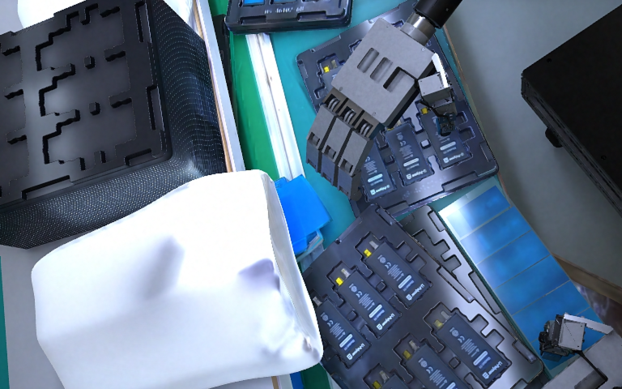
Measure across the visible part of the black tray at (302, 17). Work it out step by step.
Physical size ≈ 23.4 cm
Edges: (226, 15), (349, 15)
Apparent size = 349 - 226 = 123 px
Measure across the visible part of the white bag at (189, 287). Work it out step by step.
Physical size ≈ 32.0 cm
Edges: (35, 322), (297, 263)
Apparent size = √((297 - 35)² + (322 - 263)²) = 269 px
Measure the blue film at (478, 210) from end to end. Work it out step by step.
Physical size ≈ 8.9 cm
Edges: (453, 227), (502, 195)
Apparent size = √((502 - 453)² + (227 - 195)²) = 59 px
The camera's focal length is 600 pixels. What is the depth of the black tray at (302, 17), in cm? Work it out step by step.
Depth = focal length × physical size / apparent size = 600 × 23.4 / 123 = 114.1 cm
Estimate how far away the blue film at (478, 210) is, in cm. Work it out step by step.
Depth = focal length × physical size / apparent size = 600 × 8.9 / 59 = 90.5 cm
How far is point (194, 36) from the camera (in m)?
0.84
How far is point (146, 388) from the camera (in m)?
0.71
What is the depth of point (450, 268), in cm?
89.8
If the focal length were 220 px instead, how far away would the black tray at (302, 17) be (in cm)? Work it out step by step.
Depth = focal length × physical size / apparent size = 220 × 23.4 / 123 = 41.9 cm
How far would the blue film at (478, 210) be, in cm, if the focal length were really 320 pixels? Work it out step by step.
Depth = focal length × physical size / apparent size = 320 × 8.9 / 59 = 48.3 cm
